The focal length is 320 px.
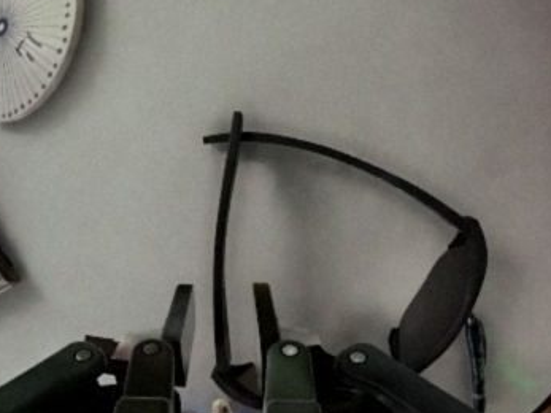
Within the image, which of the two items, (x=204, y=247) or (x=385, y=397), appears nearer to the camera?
(x=385, y=397)

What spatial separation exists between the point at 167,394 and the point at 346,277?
0.353ft

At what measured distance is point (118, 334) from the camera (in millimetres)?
164

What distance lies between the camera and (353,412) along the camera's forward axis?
79 millimetres

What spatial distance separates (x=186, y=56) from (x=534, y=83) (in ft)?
0.596

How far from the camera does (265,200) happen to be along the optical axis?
5.58 inches

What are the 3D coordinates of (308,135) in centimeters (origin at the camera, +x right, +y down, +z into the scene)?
(1.4, -3.0, 13.4)

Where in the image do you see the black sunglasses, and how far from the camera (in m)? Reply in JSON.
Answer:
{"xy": [418, 329], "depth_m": 0.144}

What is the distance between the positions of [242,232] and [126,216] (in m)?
0.057

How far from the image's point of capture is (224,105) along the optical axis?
13.0cm

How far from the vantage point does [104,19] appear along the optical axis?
0.379ft

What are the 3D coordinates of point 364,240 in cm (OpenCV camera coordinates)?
(4.2, 1.6, 14.8)

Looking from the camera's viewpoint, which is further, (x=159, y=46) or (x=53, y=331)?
(x=53, y=331)

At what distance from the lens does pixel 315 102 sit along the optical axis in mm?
130

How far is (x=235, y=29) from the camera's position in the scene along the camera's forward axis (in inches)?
4.73

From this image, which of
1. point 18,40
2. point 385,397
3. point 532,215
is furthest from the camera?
point 532,215

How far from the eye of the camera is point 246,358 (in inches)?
6.60

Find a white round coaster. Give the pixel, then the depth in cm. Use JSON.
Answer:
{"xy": [5, 56], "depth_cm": 10.9}

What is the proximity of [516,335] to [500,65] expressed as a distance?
0.582 feet
